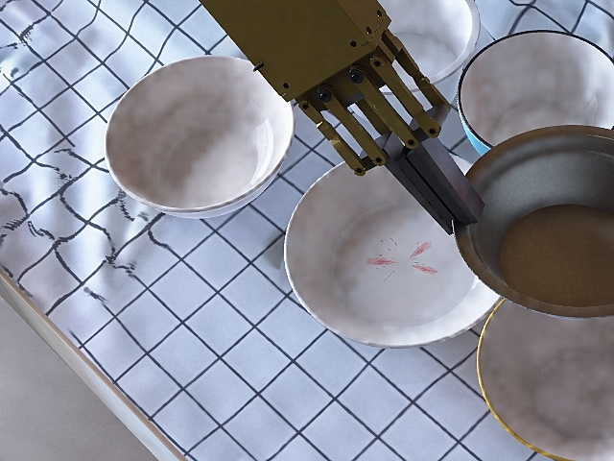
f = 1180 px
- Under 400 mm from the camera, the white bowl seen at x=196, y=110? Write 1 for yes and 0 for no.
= 0
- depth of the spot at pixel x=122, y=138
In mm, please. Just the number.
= 1043
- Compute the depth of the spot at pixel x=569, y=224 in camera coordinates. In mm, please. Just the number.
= 876
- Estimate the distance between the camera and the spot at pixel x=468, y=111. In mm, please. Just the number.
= 1011
